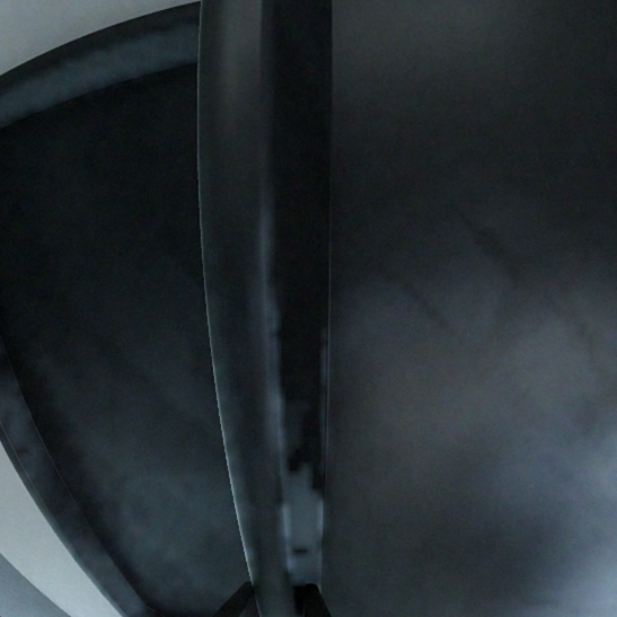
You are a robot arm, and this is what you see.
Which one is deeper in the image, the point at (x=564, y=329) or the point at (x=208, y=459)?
The point at (x=208, y=459).

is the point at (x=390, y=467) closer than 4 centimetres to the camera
No.

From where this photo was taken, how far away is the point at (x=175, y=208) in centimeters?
13.8 centimetres.

